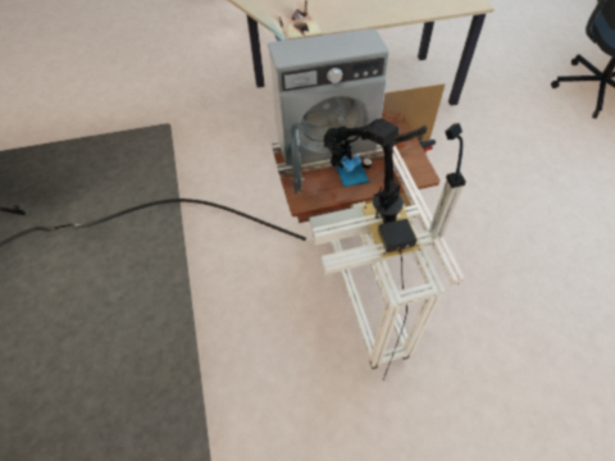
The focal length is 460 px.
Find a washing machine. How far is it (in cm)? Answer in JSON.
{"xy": [337, 73], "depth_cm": 142.1}
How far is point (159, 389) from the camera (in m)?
1.93
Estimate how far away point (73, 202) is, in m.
2.48
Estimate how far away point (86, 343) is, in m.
2.03
